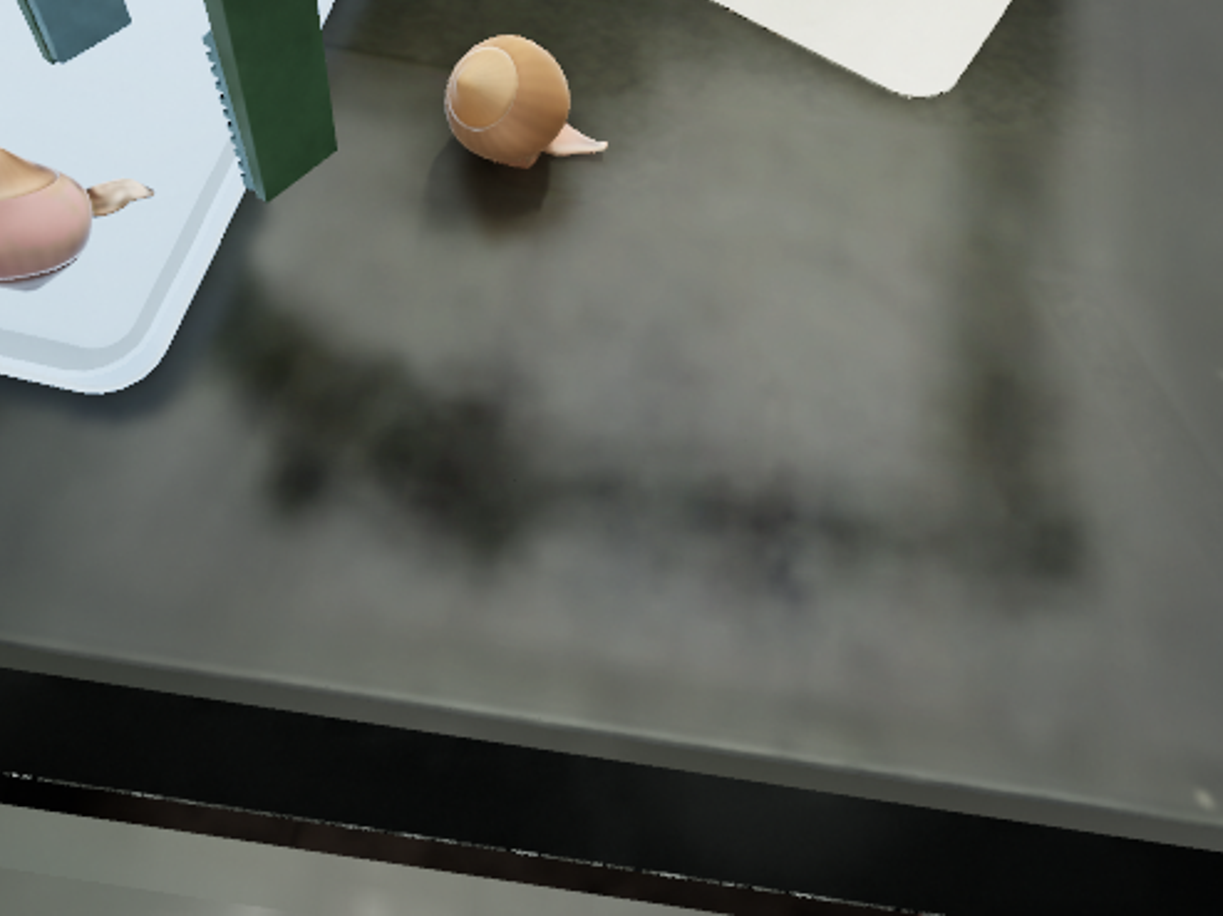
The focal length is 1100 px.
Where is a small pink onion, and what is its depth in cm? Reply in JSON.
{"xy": [43, 222], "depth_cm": 28.5}
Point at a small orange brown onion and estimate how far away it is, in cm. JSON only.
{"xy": [512, 88], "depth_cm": 31.1}
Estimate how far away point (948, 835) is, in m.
0.661
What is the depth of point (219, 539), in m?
0.282
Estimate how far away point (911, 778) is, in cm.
26.5
